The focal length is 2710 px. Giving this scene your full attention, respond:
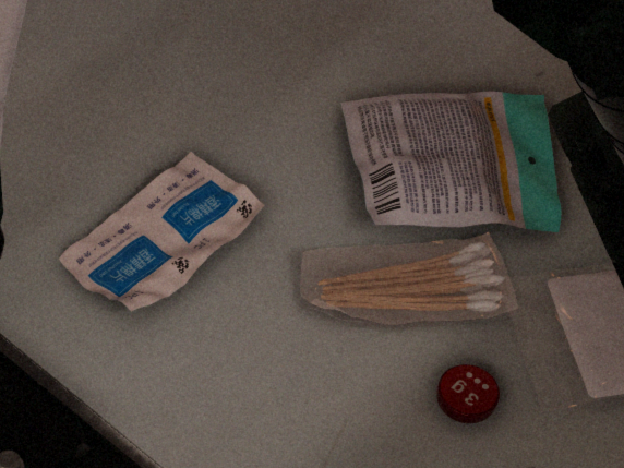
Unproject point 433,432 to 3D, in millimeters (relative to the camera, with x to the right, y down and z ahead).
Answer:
(52, 86, 1174)

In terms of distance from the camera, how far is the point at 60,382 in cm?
116.4

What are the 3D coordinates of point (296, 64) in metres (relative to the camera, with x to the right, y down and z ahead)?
(-0.008, -0.080, 1.287)

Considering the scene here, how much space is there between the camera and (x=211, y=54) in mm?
1284

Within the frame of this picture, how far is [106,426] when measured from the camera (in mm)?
1159

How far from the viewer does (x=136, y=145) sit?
1.246m

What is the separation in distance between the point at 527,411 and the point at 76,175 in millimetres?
231

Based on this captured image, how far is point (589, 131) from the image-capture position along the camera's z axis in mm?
1142

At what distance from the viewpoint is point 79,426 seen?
1.154 m

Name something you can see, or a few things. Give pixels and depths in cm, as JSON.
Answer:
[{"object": "white teal packet", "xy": [481, 141], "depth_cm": 125.0}]

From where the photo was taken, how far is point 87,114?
1253mm

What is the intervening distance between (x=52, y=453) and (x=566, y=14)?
297mm

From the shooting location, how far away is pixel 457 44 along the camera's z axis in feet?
4.291

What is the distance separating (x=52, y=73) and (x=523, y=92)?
0.224 metres

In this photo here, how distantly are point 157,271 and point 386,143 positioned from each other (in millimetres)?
124
